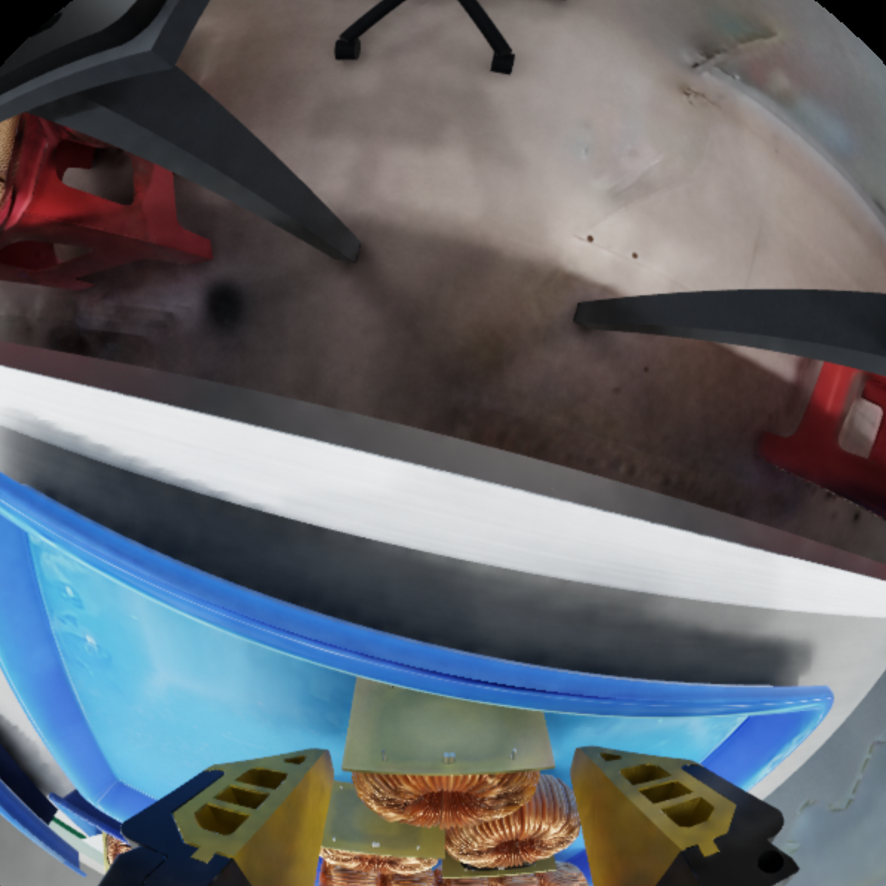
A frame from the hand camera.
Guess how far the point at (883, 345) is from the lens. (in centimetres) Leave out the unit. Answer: 13.6
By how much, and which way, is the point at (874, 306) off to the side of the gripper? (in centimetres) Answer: right: 26.2
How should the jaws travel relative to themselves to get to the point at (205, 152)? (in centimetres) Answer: left: 15.3, up: 28.0, forward: 11.1
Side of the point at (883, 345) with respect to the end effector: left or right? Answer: right
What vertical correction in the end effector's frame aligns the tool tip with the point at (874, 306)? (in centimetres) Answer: up: 18.6
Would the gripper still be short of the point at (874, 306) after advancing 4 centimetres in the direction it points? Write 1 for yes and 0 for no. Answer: 1
